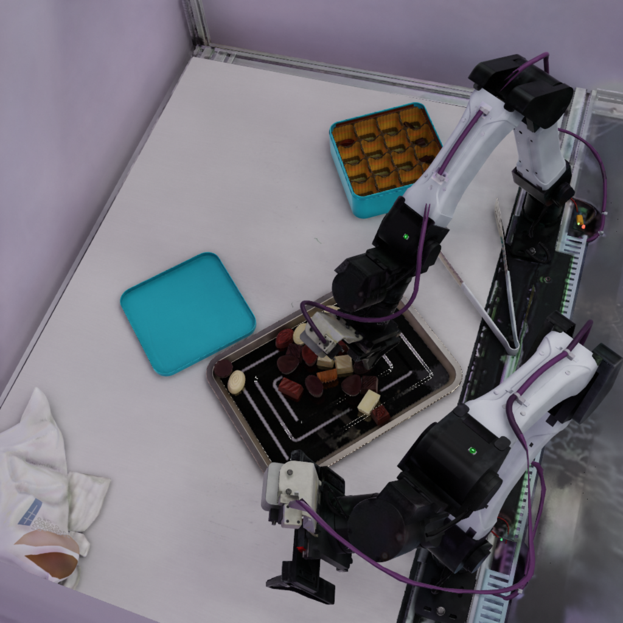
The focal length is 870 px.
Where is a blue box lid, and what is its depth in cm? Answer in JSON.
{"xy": [182, 302], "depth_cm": 148.9}
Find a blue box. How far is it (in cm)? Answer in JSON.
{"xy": [370, 207], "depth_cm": 152.4}
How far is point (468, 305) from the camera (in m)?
1.44
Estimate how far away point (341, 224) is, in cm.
154.8
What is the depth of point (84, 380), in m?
1.43
